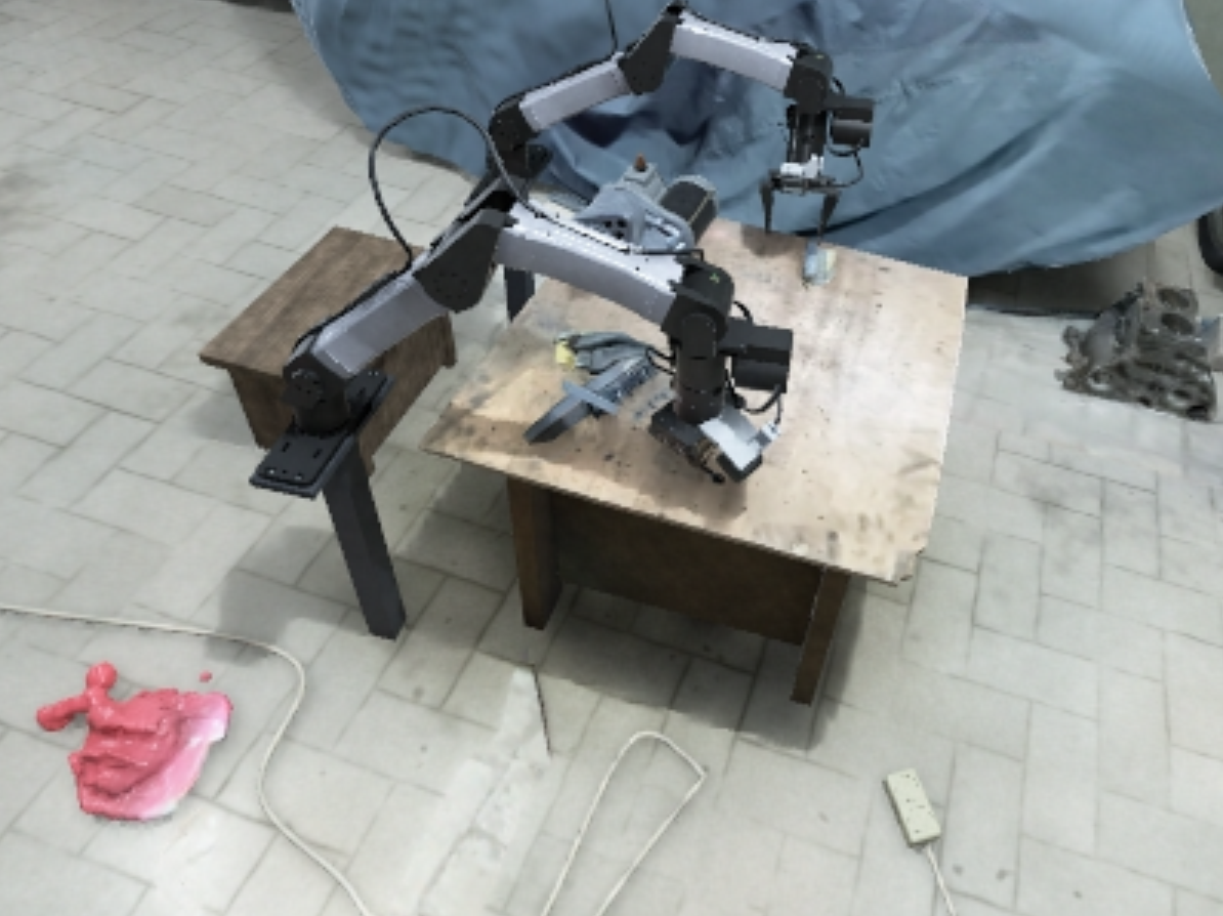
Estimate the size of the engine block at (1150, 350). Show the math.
Physical size ≈ 30.7 cm
Endpoints: (1069, 350), (1207, 350)
Apparent size = 1207 − 1069 = 138 px
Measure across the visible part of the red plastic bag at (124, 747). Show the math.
Physical size ≈ 18.4 cm
Endpoints: (106, 817), (141, 688)
Apparent size = √((141 − 106)² + (817 − 688)²) = 134 px
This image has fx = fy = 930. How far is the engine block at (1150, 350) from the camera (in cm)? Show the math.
Depth = focal length × physical size ÷ apparent size = 930 × 30.7 ÷ 138 = 206.9 cm
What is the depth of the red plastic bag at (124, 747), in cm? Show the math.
Depth = focal length × physical size ÷ apparent size = 930 × 18.4 ÷ 134 = 127.7 cm
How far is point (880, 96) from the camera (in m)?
1.904
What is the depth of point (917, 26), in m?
1.807
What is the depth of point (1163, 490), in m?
1.893
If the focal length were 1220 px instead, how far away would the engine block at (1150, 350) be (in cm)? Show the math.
Depth = focal length × physical size ÷ apparent size = 1220 × 30.7 ÷ 138 = 271.4 cm
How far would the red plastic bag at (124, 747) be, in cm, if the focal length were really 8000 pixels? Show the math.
Depth = focal length × physical size ÷ apparent size = 8000 × 18.4 ÷ 134 = 1098.5 cm
